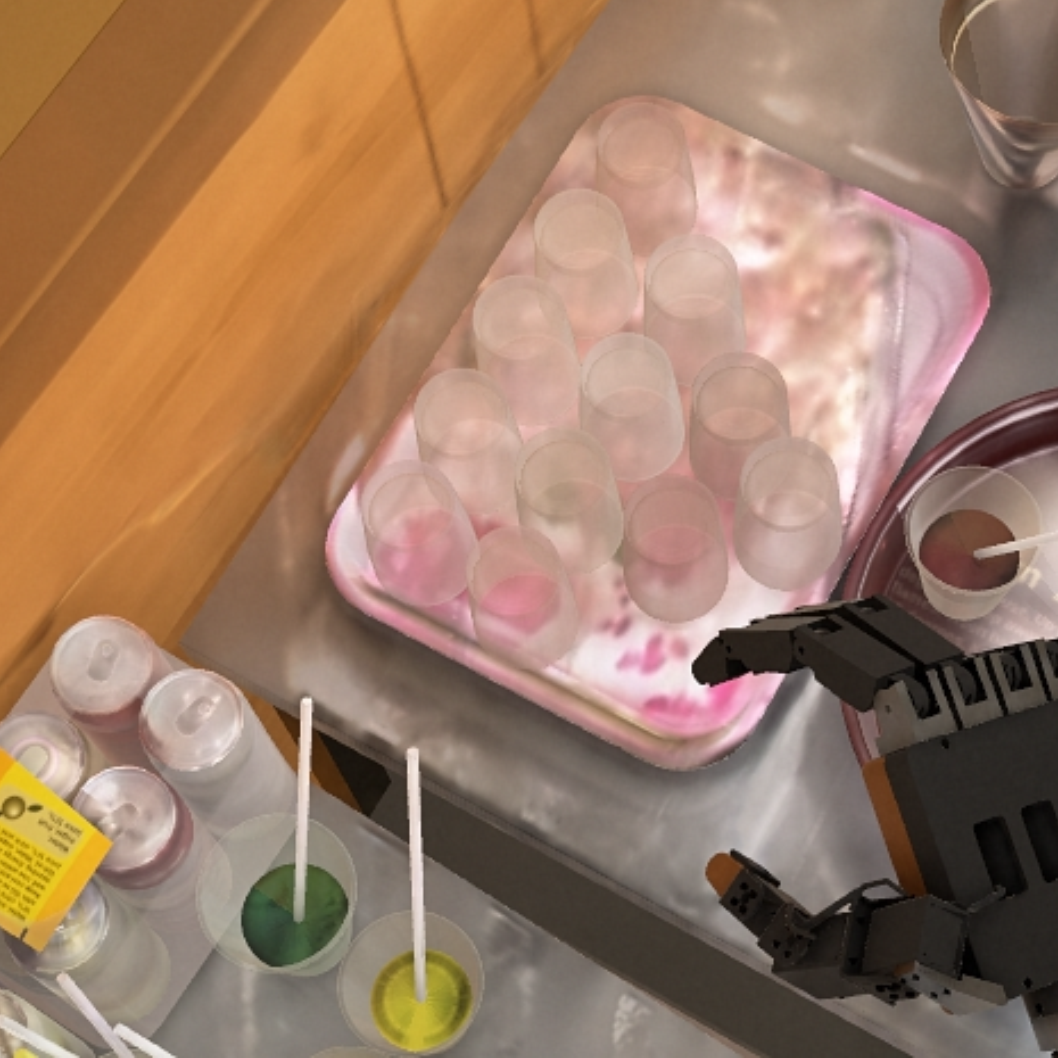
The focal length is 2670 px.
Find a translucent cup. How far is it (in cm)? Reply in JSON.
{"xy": [617, 401], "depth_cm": 144.0}
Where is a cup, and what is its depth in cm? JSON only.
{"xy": [387, 981], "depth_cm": 138.4}
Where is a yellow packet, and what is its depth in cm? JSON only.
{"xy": [39, 831], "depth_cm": 130.0}
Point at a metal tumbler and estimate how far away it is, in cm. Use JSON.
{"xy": [1020, 62], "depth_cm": 154.8}
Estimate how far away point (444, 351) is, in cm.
153.6
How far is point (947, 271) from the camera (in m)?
1.549
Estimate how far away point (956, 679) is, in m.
1.195
